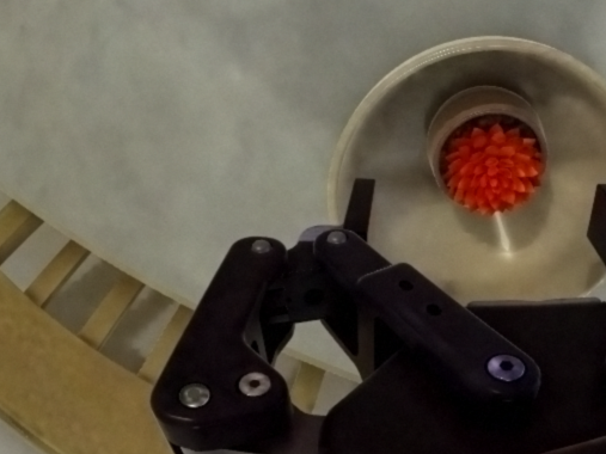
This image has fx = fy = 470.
(1) Find the distance between point (363, 263) and the camera. I need it in m. Tell me briefly.
Solution: 0.105 metres.
(2) Need the farther of point (479, 445) and point (281, 276) from the camera. Answer in a sentence.
Solution: That would be point (281, 276).
(3) Which one is closer up, point (465, 17) or point (151, 184)? Answer in a sentence.
Solution: Point (465, 17) is in front.
(4) Looking at this photo, what's the depth of point (106, 373) (m)? Tell me briefly.
Solution: 0.364 metres from the camera.
(5) How far off is point (385, 192) from whoever took this picture (m)? Tell me briefly.
Solution: About 0.256 metres.
(6) How far does point (465, 17) sit from point (385, 192) (m)? Tell me briefly.
Solution: About 0.107 metres apart.
